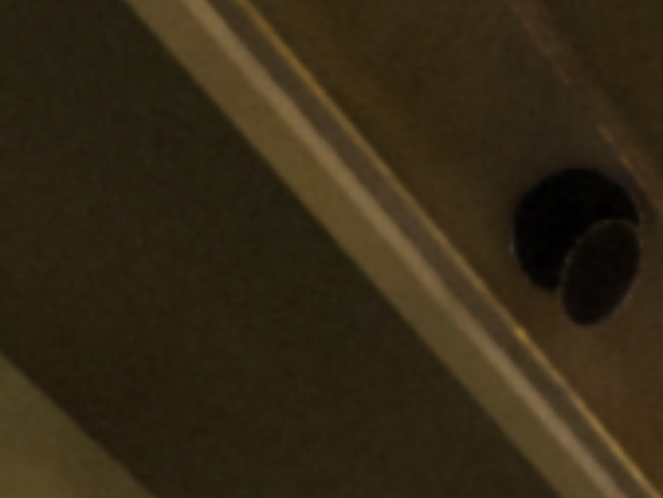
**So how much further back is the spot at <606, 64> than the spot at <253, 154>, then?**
114 millimeters

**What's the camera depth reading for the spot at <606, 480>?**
882 millimeters

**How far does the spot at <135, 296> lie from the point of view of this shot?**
769 millimeters

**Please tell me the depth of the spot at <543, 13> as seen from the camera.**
845 millimeters

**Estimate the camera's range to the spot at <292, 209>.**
761 millimeters

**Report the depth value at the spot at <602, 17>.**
851 millimeters

